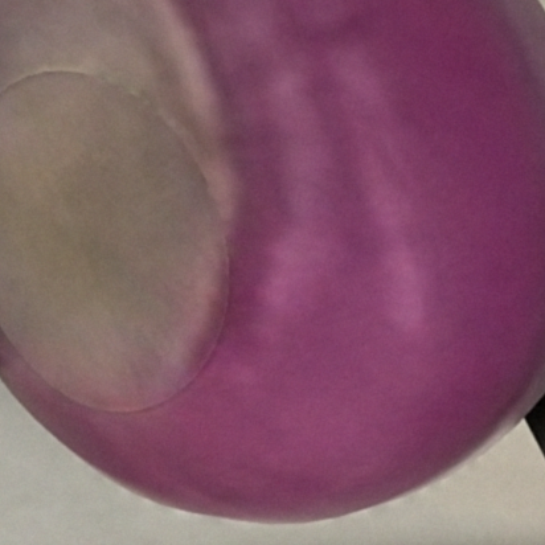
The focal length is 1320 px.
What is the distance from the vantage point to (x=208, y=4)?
0.256 feet

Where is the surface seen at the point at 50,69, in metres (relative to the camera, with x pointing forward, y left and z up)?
(0.082, 0.014, 0.013)

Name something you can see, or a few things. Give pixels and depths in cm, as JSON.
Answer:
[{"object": "red onion", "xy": [254, 168], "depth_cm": 7.7}]

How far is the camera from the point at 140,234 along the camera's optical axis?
8.1 centimetres

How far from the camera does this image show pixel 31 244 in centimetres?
8.7

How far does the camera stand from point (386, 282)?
0.253ft

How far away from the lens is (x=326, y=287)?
78mm

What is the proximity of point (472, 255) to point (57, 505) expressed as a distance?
0.176 m

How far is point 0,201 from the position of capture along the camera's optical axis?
0.088m

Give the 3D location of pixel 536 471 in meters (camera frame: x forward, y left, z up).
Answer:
(0.241, -0.048, -0.036)

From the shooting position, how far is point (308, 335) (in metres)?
0.079

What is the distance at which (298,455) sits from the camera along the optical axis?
8.5 cm
